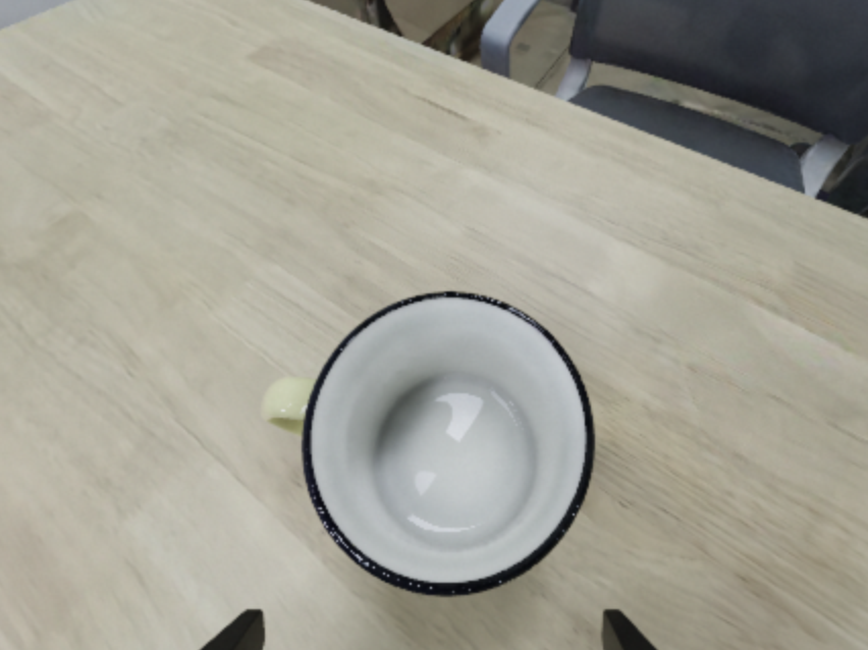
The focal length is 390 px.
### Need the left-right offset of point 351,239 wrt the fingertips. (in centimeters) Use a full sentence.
For the fingers to line up with point 351,239, the hand should shift 7.1 centimeters to the left.

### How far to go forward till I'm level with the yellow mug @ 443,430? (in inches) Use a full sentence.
Along the tool axis, the yellow mug @ 443,430 sits beyond the tool tip by 3.9 inches.

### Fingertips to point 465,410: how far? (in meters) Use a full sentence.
Right now, point 465,410 is 0.108 meters from the gripper tips.

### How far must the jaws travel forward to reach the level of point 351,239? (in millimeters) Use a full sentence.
Along the tool axis, point 351,239 sits beyond the tool tip by 189 millimeters.

